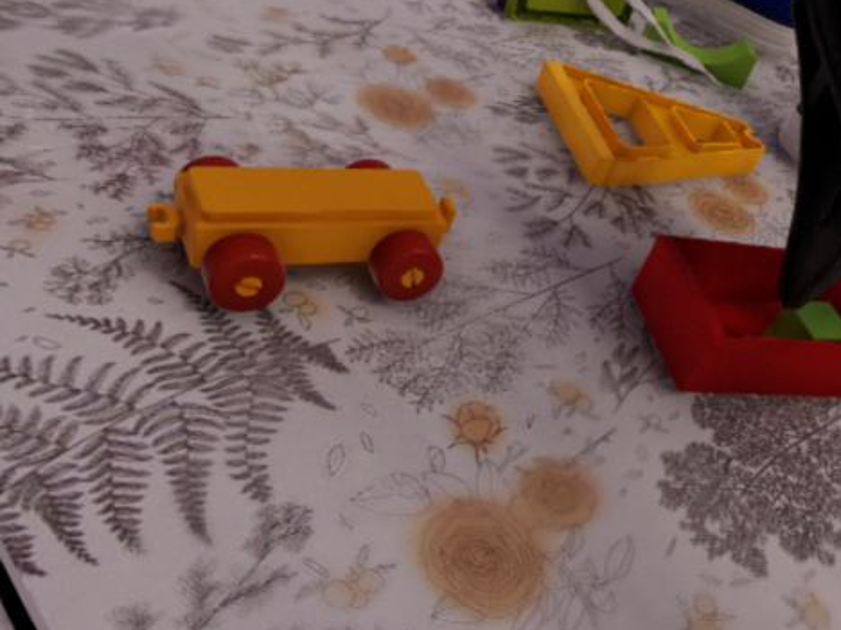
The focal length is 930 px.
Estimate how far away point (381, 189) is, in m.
0.36
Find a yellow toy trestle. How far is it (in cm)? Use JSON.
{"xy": [572, 115], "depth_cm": 49.6}
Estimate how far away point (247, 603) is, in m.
0.26
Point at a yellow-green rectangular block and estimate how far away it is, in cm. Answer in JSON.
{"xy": [541, 0], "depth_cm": 59.2}
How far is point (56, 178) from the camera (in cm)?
35.3
